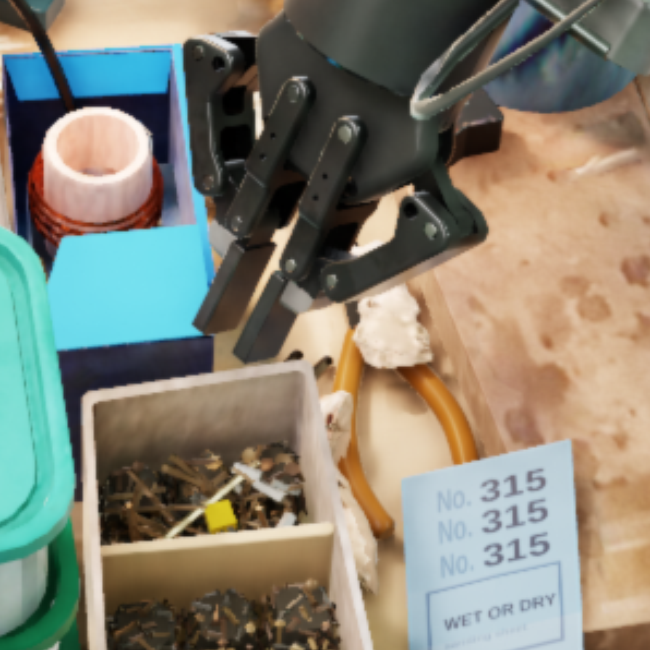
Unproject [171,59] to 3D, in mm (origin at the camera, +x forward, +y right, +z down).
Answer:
(1505, -61, -104)

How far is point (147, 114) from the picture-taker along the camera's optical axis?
1532 mm

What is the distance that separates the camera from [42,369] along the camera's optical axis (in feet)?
4.116

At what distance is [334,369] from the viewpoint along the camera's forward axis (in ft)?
5.022

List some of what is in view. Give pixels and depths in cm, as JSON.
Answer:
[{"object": "blue sandpaper sheet", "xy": [465, 533], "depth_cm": 146.3}]

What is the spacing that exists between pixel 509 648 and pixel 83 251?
218mm

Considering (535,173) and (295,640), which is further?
(535,173)

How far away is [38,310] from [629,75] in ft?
1.334

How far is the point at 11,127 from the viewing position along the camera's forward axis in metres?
1.529

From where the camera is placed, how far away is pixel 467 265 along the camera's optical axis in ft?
5.035

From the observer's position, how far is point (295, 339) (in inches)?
60.61

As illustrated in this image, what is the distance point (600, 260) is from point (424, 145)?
0.230 m

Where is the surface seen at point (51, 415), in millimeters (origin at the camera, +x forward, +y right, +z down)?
(1243, -89, 29)

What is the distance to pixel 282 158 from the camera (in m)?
1.354

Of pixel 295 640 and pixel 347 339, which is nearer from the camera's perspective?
pixel 295 640

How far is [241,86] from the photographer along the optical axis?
138.5 cm

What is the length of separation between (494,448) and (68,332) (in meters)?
0.188

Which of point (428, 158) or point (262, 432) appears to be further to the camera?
point (262, 432)
